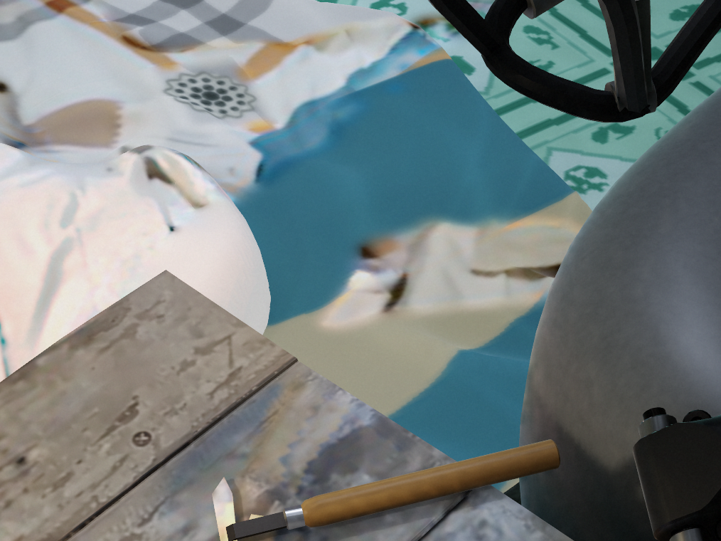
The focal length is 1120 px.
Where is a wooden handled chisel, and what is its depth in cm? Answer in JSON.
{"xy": [465, 473], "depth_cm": 45.0}
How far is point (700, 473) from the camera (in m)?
0.26
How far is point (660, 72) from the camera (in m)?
0.19
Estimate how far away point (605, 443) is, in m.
0.54
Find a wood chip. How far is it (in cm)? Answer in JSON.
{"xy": [224, 492], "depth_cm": 45.2}
